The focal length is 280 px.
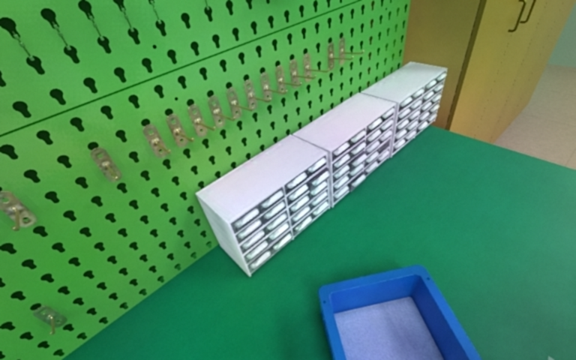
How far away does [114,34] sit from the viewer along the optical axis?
1.531 feet

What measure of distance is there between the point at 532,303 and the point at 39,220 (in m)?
1.01

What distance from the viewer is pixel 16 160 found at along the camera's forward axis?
1.472 feet

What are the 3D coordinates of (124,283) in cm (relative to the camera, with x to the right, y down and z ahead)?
(-39.6, 24.9, 68.3)

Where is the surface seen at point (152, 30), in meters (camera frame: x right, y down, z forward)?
(-0.240, -0.265, 0.501)

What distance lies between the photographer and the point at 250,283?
743 millimetres

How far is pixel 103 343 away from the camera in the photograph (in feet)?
2.21

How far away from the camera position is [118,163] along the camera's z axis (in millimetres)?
556

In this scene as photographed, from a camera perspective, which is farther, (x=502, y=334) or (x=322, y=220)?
(x=322, y=220)

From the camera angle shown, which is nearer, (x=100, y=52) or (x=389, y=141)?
(x=100, y=52)

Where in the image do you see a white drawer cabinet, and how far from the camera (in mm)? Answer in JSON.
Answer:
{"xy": [296, 187], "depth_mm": 733}

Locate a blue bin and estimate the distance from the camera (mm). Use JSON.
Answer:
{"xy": [458, 340], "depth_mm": 499}

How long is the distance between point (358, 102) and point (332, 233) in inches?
17.52

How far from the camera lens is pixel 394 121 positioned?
957 mm

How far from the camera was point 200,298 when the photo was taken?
0.73m

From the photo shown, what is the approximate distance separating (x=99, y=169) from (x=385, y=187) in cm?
79.4

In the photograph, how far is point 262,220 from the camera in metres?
0.70

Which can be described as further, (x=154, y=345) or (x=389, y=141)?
(x=389, y=141)

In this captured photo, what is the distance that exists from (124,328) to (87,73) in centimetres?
59.3
